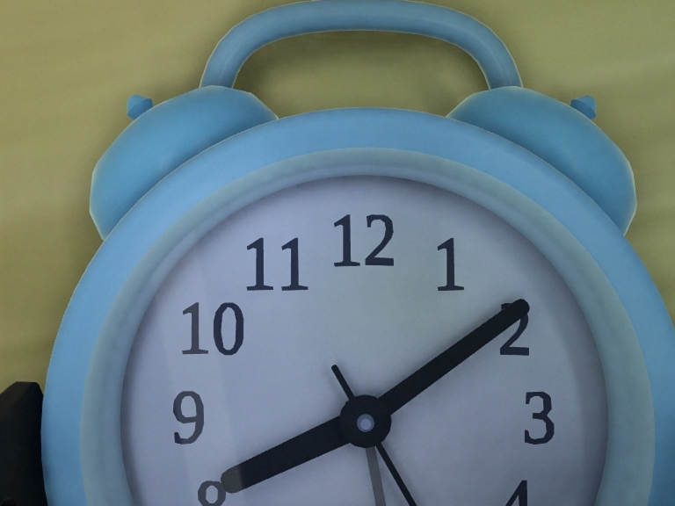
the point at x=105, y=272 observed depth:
3.7 in
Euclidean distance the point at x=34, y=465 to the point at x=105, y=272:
1.1 in
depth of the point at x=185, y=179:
3.8 in
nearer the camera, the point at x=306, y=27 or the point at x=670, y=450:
the point at x=670, y=450
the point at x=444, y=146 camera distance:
3.8 in
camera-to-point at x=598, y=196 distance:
4.0 in
